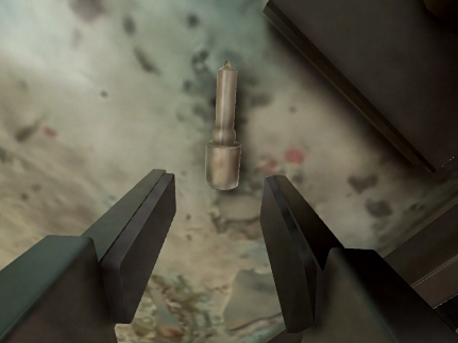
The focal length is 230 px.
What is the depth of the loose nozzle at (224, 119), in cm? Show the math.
Actual size ≈ 4.5 cm
Endpoints: (221, 189), (228, 60)
Apparent size = √((228 − 221)² + (189 − 60)²) = 129 px
Distance = focal length × actual size / apparent size = 230 × 4.5 / 129 = 8.0 cm
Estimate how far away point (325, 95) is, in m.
0.089
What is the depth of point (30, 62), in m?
0.086
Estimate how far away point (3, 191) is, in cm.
10.9
